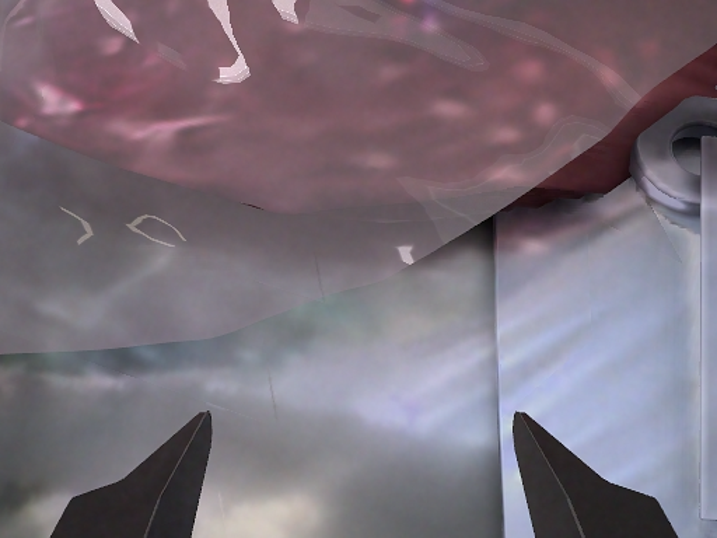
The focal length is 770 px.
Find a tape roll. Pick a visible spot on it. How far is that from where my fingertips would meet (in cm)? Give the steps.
Where the fingertips would meet: at (362, 420), depth ≈ 14.0 cm
Tape roll: at (654, 150), depth ≈ 27.8 cm
Ahead = object depth − fingertip depth = 27.8 − 14.0 = 13.8 cm
Right of the fingertips ≈ 10.6 cm
Down from the fingertips ≈ -7.0 cm
Total distance = √(ahead² + right² + down²) = √(13.8² + 10.6² + (-7.0)²) = 18.8 cm
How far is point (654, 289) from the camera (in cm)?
28.2
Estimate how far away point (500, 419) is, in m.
0.277
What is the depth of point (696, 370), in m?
0.275
